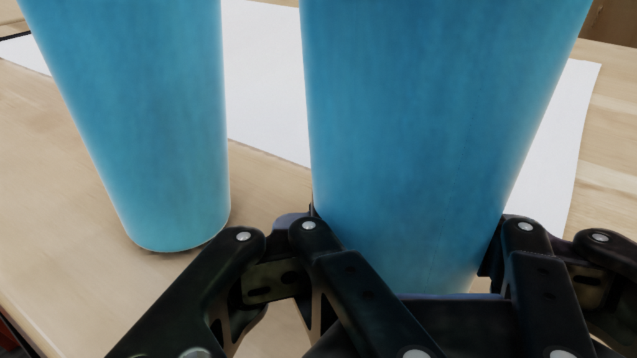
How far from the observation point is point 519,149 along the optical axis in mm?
100

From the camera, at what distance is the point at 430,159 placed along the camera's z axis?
94 mm

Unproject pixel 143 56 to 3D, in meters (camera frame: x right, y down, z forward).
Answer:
(-0.059, -0.042, 0.138)

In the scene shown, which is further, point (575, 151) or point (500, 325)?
point (575, 151)

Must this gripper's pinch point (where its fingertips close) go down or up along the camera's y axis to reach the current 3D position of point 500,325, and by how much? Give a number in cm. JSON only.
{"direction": "down", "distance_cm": 2.4}

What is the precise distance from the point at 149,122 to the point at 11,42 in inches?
16.37

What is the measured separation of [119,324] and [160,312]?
0.108 metres

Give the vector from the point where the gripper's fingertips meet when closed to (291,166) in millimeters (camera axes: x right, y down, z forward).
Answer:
(-47, -16, 102)

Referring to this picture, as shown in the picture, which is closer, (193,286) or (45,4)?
(193,286)

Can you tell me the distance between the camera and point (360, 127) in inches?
3.77

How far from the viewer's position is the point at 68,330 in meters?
0.170

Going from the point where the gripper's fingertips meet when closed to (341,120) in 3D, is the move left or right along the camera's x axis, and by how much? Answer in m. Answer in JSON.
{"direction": "left", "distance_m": 0.023}

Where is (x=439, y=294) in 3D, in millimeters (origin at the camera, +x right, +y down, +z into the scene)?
(37, 35, 124)

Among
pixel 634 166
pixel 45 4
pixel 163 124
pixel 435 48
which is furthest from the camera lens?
pixel 634 166

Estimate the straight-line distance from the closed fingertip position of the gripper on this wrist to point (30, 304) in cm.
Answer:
16.4

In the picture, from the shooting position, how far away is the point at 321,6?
0.290ft

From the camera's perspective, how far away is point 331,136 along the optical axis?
0.342 ft

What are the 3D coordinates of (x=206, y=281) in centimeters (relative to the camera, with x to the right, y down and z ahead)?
(-2.6, 2.4, 9.4)

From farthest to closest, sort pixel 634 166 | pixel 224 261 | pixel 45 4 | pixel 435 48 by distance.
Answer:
pixel 634 166
pixel 45 4
pixel 224 261
pixel 435 48

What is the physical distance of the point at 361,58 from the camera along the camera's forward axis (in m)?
0.086

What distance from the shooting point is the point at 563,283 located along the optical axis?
0.289 ft

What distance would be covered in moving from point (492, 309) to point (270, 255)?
57 millimetres

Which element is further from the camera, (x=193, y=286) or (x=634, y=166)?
(x=634, y=166)

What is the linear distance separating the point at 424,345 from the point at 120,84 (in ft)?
0.421

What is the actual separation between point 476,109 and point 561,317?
4.4 cm

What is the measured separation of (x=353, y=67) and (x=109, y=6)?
86 mm

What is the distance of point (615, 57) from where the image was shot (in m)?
0.455
